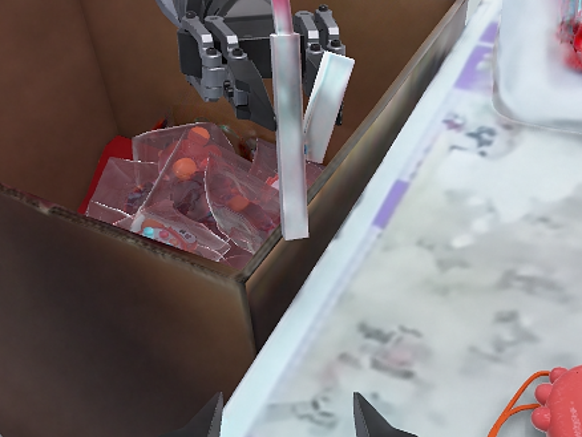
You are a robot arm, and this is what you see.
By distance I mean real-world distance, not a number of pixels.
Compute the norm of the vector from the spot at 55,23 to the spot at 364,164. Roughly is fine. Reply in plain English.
58 cm or so.
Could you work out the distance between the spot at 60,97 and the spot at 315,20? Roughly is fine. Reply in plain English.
That's roughly 69 cm.
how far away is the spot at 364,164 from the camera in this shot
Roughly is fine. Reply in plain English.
Around 55 cm.
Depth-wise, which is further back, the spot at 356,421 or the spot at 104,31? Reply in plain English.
Looks like the spot at 104,31.
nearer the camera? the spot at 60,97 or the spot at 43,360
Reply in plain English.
the spot at 43,360
